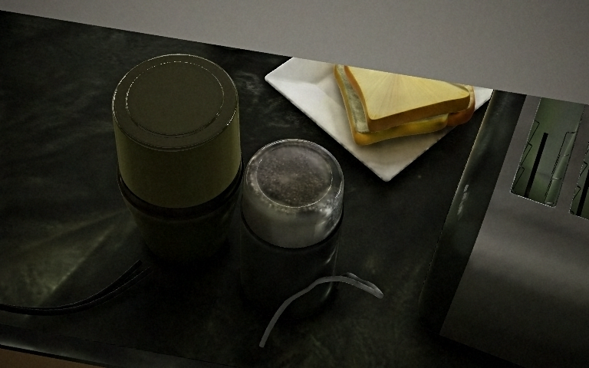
> Need depth of the translucent grey cap at (307,206) from the camera.
0.758m
> Work out how far the grey curved strip at (371,290) is from the camera's viewpoint.
0.809m
> What's the distance to the surface at (97,50) from the camera position?
1.064m
> Tell me how far into the scene the surface at (409,176) sits, measured from the camera.
0.989m
> How far away does the white plate at (387,159) sit from the point where this was shot?
0.982m
> Now determine: the surface at (456,103) or the surface at (438,300), which is farther from the camera?
The surface at (456,103)
